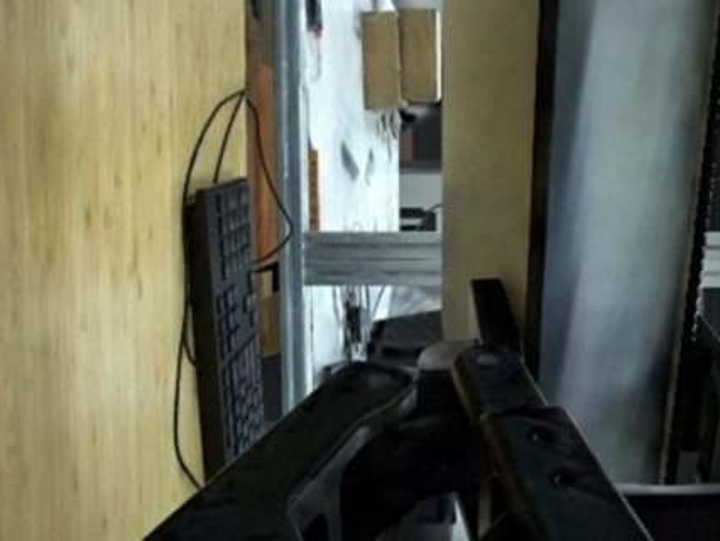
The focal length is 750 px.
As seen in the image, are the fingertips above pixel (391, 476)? Yes.
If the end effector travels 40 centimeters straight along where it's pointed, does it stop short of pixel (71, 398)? no
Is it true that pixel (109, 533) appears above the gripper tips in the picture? No.
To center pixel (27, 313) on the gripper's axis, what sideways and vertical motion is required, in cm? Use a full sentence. The alignment correction needed for pixel (27, 313) in the gripper's own frame is 24.5 centimeters to the left and 9.5 centimeters down.
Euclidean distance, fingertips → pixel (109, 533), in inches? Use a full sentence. The separation between the fingertips and pixel (109, 533) measures 16.7 inches.
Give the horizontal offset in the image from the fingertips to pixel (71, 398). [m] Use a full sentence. The off-center distance of pixel (71, 398) from the gripper centerline is 0.242 meters to the left.
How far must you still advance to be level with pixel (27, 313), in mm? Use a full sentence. Along where the gripper points, the separation between its tips and pixel (27, 313) is 206 millimeters.
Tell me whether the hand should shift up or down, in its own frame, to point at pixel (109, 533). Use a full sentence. In the gripper's frame, the vertical direction toward pixel (109, 533) is down.
